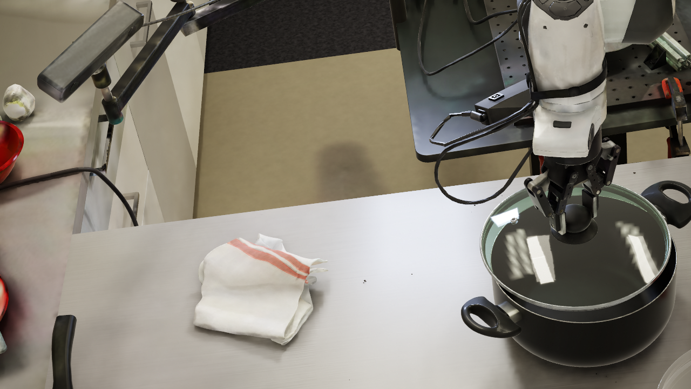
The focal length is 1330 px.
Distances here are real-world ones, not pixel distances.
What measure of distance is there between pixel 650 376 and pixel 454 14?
0.855 meters

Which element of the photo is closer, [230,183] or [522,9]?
[522,9]

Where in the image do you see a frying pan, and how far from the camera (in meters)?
[60,330], 1.822 meters

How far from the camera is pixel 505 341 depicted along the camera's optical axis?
1.806 metres

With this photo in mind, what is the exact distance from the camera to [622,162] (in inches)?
86.85

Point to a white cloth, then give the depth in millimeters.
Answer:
[252, 285], 1918 millimeters

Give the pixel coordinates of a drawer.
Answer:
(135, 183)

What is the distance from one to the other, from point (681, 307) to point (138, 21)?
83.0 centimetres

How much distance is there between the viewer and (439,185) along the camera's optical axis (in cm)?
164.2

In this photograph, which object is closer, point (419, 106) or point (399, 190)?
point (419, 106)

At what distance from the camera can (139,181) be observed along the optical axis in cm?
275.8

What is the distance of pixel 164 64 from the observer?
10.535 ft

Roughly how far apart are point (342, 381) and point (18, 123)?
2.886 ft

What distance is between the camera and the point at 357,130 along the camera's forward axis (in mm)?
3695

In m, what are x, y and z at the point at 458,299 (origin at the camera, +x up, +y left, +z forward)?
(-0.147, -0.159, 1.877)

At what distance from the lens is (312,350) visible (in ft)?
6.037

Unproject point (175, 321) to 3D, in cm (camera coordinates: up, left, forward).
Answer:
(-18.2, 24.4, 192.1)

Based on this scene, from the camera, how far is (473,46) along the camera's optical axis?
226.6 cm

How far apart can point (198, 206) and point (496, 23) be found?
4.758ft

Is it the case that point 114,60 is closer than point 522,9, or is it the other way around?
point 522,9
